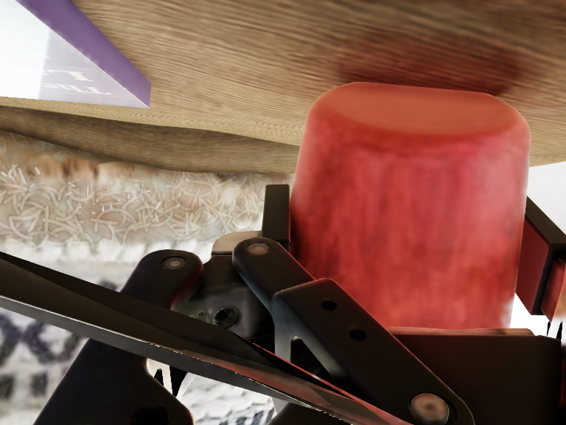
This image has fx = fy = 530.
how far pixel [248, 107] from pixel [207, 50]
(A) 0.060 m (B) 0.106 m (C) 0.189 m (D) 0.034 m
(A)
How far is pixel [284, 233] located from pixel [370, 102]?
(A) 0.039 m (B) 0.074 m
(A)
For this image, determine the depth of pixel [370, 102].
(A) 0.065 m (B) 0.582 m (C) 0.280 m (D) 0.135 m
(D)
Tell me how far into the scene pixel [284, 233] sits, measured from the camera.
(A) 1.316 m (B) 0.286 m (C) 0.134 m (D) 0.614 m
(C)
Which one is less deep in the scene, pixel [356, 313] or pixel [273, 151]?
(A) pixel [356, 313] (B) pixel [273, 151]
(A)
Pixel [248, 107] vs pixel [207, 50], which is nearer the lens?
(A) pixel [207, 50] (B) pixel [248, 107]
(A)
